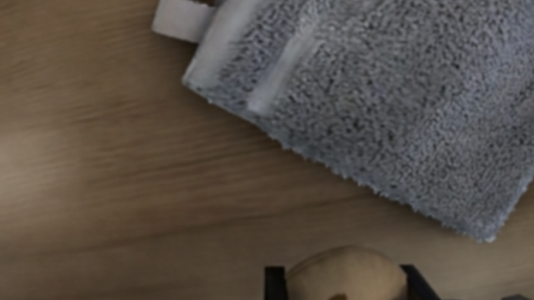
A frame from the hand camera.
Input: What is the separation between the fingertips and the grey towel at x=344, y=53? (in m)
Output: Roughly 0.095 metres.
